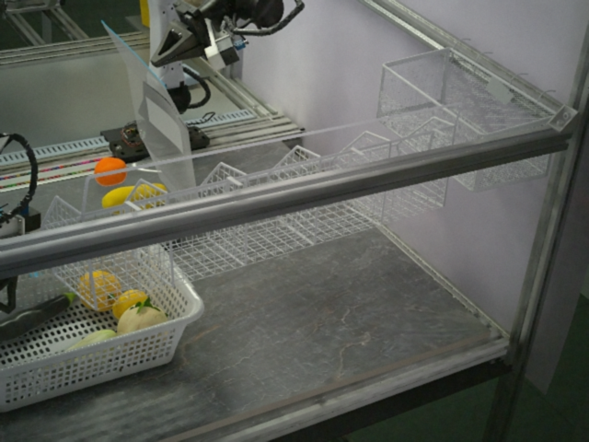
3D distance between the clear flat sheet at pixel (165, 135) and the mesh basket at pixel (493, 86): 60 centimetres
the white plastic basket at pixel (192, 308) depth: 148 centimetres
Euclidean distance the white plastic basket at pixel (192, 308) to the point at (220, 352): 11 centimetres
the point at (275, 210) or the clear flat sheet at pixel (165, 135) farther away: The clear flat sheet at pixel (165, 135)
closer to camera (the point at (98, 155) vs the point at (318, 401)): The point at (318, 401)
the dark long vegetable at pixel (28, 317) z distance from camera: 153 centimetres
